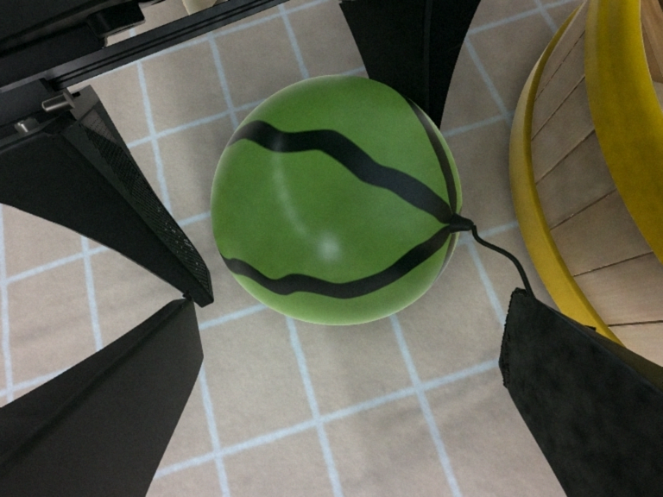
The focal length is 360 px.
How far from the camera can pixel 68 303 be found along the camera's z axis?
0.153m

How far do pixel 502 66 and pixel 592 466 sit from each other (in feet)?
0.531

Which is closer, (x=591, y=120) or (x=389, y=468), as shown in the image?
(x=591, y=120)

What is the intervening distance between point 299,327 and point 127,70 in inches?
6.26

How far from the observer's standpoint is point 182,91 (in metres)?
0.176

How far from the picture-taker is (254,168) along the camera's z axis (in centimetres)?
8.1

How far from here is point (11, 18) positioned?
0.226 feet

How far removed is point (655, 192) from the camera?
83 millimetres

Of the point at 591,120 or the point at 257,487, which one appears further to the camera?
the point at 257,487

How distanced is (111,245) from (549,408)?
11.4cm

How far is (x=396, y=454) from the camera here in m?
0.127

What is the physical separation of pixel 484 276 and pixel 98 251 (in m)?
0.164

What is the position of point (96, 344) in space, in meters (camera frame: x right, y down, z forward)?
(-0.097, 0.040, 0.147)

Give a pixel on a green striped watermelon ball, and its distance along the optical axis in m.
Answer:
(385,190), 0.077 m

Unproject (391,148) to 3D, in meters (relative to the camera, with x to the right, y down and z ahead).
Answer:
(0.013, -0.022, 0.079)

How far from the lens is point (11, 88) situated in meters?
0.084

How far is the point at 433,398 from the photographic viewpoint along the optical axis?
13.1 cm

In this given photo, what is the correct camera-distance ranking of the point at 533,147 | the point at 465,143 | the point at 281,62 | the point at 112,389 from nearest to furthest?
1. the point at 112,389
2. the point at 533,147
3. the point at 465,143
4. the point at 281,62
